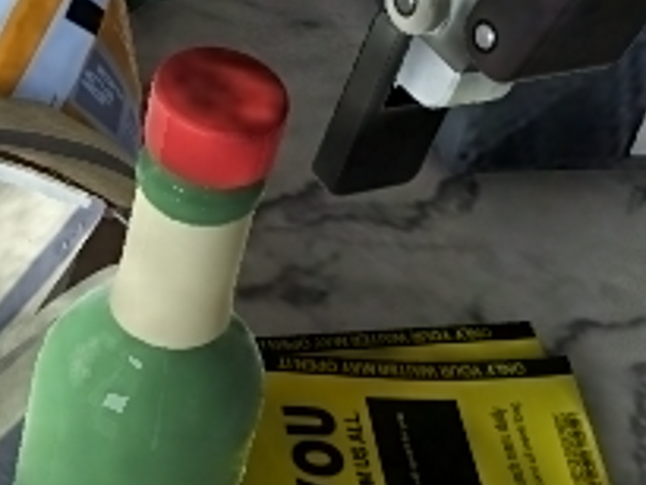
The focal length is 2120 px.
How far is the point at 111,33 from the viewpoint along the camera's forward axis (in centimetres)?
60.0

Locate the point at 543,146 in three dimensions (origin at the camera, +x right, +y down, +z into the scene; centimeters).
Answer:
(7.0, -3.0, 66.9)

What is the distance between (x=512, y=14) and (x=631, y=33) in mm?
24

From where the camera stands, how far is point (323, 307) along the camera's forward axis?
2.015 feet

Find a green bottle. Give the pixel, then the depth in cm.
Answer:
(127, 461), 43.4 cm

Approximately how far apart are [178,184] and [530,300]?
10.07 inches

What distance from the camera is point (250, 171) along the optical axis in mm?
391

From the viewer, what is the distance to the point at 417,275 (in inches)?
24.88

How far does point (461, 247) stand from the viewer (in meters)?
0.645

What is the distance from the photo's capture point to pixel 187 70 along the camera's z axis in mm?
393

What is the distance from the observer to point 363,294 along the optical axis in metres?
0.621

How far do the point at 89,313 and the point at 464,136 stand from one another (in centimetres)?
24.1

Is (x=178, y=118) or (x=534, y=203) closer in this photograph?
(x=178, y=118)

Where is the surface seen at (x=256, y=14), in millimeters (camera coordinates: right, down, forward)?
(-22, -77, 709)

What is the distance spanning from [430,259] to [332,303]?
0.128 feet

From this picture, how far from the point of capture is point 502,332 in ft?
2.031

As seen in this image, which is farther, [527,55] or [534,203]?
[534,203]

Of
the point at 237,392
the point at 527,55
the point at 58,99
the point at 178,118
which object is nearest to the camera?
the point at 527,55
